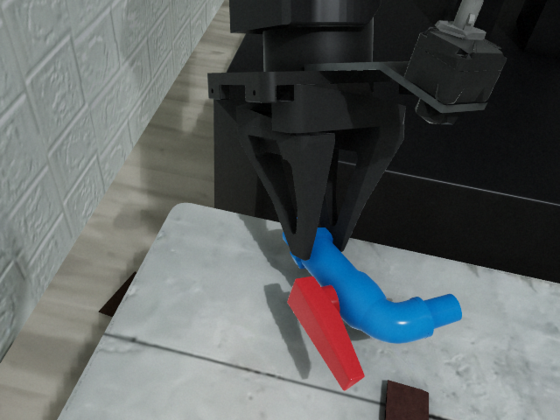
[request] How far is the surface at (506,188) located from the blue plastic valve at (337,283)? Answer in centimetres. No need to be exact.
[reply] 26cm
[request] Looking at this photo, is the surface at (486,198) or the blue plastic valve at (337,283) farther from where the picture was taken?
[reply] the surface at (486,198)
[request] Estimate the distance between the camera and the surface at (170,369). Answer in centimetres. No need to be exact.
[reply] 29cm
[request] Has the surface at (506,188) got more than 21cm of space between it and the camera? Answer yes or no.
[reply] yes
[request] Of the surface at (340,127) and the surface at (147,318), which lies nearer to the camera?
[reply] the surface at (340,127)
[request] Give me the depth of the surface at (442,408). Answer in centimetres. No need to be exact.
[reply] 29cm
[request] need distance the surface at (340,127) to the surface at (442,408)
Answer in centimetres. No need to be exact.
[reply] 16cm
